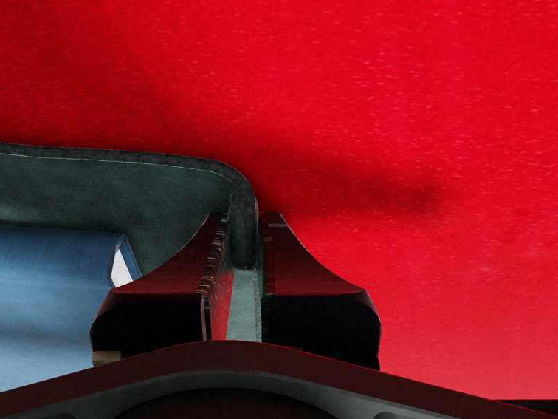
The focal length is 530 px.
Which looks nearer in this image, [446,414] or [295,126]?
[446,414]

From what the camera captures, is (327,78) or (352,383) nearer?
(352,383)

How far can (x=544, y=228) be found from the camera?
0.171 metres

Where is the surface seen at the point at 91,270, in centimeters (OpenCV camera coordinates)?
(-6.2, 2.0, 17.4)

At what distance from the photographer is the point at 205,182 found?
16.4 cm

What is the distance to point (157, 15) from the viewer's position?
0.128 m

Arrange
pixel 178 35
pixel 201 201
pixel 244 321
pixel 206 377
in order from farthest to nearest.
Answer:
pixel 244 321, pixel 201 201, pixel 178 35, pixel 206 377

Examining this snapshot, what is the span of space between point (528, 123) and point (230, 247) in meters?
0.091

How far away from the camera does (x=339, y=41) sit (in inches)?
5.06

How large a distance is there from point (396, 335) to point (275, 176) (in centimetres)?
10.5

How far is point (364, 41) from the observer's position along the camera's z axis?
12.8 centimetres

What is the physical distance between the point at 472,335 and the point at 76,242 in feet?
0.531

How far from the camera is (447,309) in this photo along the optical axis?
0.211 m

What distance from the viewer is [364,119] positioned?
14.5 cm

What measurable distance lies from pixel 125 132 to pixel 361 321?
0.296ft

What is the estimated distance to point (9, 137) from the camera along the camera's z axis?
6.46 inches

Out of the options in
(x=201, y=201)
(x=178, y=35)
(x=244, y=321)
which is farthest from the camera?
(x=244, y=321)

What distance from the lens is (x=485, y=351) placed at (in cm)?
23.3

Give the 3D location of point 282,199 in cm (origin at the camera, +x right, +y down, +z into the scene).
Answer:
(0.1, -0.3, 17.3)

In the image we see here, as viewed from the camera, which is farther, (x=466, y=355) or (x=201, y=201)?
(x=466, y=355)

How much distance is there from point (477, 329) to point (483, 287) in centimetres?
3.0

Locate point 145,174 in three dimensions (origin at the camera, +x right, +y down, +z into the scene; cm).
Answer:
(-4.2, -1.1, 16.5)

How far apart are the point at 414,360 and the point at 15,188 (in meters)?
0.183
